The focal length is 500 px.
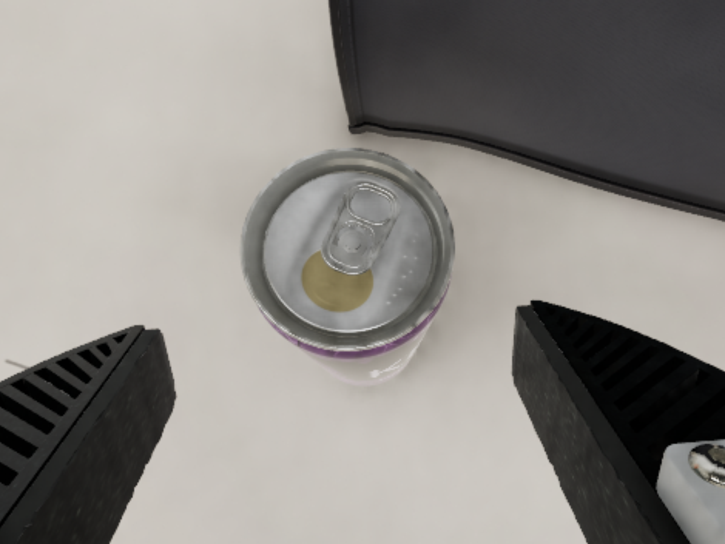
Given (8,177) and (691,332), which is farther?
(8,177)

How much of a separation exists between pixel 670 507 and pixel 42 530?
8.9cm

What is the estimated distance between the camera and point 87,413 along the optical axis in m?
0.096

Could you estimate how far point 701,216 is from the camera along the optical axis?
0.941 ft

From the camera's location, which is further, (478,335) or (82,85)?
(82,85)

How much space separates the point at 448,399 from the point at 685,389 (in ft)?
0.588

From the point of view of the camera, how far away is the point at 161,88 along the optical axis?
32.2 cm

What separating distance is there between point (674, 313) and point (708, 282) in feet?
0.097

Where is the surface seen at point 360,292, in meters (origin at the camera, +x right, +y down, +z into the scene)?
(0.000, 0.005, 0.129)

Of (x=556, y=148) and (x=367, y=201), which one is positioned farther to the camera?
(x=556, y=148)

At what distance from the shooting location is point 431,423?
26.1cm

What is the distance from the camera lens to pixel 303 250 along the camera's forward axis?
13.2 centimetres

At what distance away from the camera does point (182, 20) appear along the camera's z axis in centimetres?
33.5

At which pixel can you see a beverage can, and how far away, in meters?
(352, 276), 0.130 meters

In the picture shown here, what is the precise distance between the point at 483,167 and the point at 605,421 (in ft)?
0.781

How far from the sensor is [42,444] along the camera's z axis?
0.089m

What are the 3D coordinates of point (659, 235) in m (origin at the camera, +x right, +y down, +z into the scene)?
(0.178, -0.022, 0.285)

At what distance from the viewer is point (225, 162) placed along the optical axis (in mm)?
306
